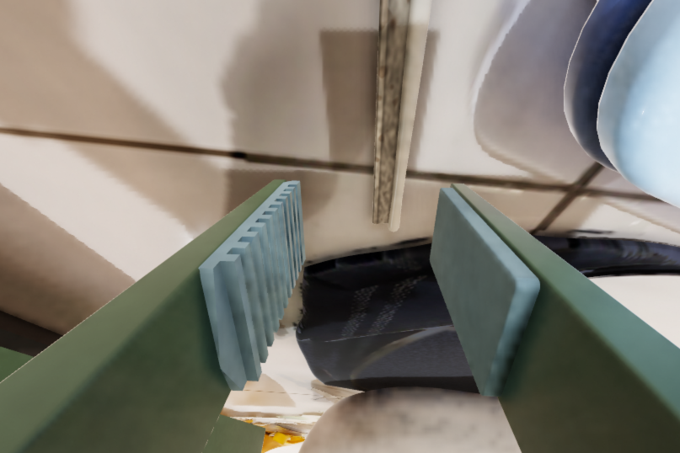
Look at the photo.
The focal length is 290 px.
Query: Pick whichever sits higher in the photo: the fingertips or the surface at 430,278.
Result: The fingertips
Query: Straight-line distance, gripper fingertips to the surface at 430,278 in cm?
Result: Roughly 6.5 centimetres
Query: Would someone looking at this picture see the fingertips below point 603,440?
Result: No
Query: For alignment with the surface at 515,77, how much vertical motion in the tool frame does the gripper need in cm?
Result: 3.7 centimetres up
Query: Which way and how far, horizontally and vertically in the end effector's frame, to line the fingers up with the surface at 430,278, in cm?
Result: 3.0 centimetres right / 4.3 centimetres down
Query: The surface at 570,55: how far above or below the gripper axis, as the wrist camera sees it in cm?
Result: 4.1 centimetres up
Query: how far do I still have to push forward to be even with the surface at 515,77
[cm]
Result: Roughly 0.9 centimetres
